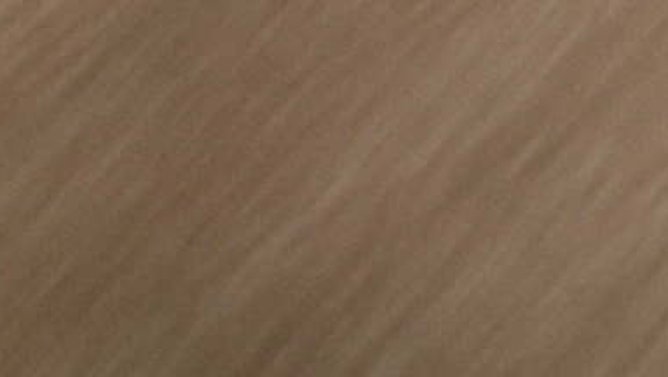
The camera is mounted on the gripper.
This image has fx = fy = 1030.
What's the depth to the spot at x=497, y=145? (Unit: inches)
8.1
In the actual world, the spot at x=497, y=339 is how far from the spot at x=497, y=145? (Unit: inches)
1.5
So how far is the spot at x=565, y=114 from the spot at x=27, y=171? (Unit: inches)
4.3
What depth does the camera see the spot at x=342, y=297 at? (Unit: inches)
7.8
